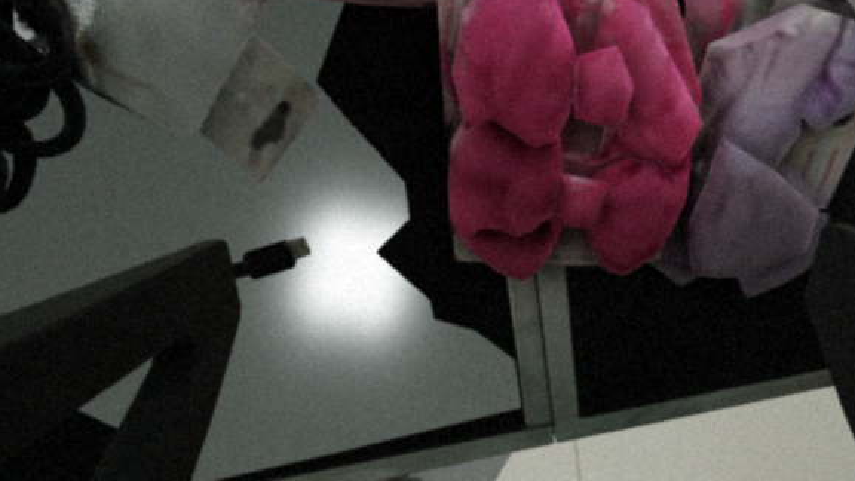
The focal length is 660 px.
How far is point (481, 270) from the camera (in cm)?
22.6
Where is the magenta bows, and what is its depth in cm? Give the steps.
Pixel: (544, 143)
Edges: (441, 63), (690, 49)
Apparent size = sqrt((690 - 441)**2 + (63 - 49)**2) = 249 px
True size ~ 7.0 cm
Distance from the camera = focal length * true size / apparent size = 660 * 7.0 / 249 = 18.6 cm
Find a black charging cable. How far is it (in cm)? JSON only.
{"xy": [251, 263], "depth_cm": 20.6}
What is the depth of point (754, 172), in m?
0.201
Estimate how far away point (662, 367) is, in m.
0.252
